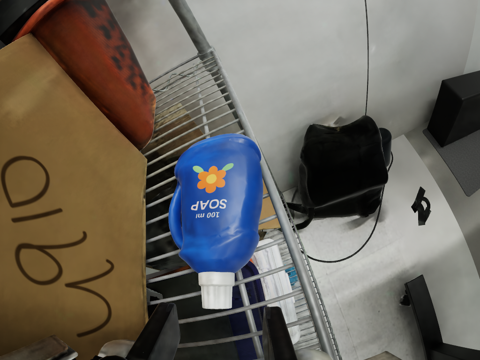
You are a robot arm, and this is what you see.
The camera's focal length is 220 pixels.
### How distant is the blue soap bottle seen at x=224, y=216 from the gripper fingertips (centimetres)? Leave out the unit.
6.5

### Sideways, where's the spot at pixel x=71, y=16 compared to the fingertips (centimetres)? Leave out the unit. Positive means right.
-14.7

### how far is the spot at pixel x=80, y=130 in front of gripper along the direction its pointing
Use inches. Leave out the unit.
3.0

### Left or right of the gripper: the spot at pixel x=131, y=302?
left

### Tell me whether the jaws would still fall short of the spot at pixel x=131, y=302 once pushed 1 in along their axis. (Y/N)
Y

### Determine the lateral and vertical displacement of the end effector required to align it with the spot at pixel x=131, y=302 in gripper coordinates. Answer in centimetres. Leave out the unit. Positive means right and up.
-7.4, -3.2

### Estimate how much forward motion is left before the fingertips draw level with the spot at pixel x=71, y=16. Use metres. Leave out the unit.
0.046

